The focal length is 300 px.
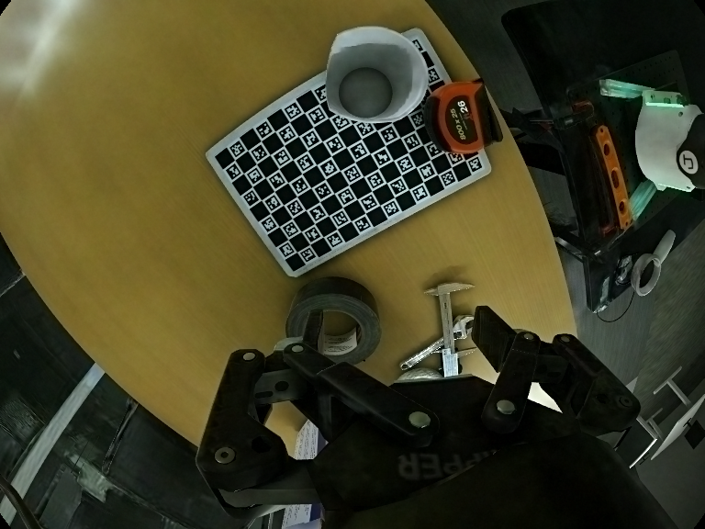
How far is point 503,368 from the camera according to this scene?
0.09 metres

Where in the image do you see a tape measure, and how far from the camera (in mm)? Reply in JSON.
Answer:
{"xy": [456, 112], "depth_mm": 263}

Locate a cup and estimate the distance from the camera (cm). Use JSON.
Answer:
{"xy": [389, 84], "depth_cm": 28.4}

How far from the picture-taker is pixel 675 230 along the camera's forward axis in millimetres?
407

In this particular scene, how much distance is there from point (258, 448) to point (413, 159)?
1.078ft

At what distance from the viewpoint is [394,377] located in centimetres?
48.3

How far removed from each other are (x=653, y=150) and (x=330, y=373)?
1.831ft

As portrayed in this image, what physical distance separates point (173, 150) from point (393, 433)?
39.6 centimetres

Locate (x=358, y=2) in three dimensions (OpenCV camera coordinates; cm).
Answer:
(0.7, -30.3, 25.0)

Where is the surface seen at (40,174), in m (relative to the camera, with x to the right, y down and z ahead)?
(-0.558, -0.160, 0.303)

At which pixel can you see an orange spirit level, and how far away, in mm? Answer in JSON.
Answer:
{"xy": [611, 167], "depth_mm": 332}

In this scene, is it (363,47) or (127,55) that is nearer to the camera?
(363,47)

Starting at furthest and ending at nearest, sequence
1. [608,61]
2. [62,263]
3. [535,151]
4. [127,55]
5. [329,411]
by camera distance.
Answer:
[535,151]
[62,263]
[608,61]
[127,55]
[329,411]

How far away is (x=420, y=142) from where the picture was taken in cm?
32.0

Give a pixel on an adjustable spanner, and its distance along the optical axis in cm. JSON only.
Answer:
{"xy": [438, 343], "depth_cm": 44.4}

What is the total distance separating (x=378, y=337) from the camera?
0.39 meters

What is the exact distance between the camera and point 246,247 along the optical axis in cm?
37.7

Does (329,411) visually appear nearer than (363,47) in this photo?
Yes

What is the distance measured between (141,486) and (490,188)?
986 mm

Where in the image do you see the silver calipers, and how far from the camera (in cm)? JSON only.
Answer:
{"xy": [454, 365], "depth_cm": 45.5}

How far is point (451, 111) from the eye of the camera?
263 millimetres

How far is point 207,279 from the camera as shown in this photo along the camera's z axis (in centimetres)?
39.6
